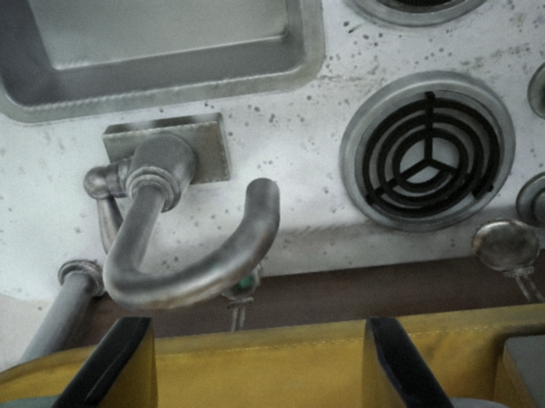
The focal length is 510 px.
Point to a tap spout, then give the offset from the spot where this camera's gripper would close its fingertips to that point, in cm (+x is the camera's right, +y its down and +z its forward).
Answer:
(203, 283), offset (-2.9, 0.4, 12.1)

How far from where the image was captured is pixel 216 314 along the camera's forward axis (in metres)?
0.43

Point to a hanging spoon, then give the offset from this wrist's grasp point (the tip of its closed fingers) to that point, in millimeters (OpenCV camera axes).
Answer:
(501, 253), offset (164, 4, 254)

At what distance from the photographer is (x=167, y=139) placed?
0.37 metres

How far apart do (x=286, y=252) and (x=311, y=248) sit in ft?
0.07

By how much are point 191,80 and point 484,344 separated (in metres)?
0.28

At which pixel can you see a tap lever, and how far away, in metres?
(98, 184), 0.362 metres

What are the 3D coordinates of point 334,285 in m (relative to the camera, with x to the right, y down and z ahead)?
(0.054, 0.070, 0.442)

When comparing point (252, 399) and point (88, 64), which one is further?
point (88, 64)

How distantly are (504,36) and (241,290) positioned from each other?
0.26 meters

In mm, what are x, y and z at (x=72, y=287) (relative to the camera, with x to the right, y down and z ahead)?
(-172, 72, 439)

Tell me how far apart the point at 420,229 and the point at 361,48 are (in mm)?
156

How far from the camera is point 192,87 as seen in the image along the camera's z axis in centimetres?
37.7

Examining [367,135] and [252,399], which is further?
[367,135]

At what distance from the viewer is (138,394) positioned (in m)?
0.09

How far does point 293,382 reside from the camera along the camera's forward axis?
0.18 metres

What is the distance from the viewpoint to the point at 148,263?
461 millimetres

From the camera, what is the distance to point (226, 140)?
39.9 centimetres

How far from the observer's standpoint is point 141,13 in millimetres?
417

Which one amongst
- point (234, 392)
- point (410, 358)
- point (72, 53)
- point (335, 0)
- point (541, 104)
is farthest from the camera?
point (72, 53)
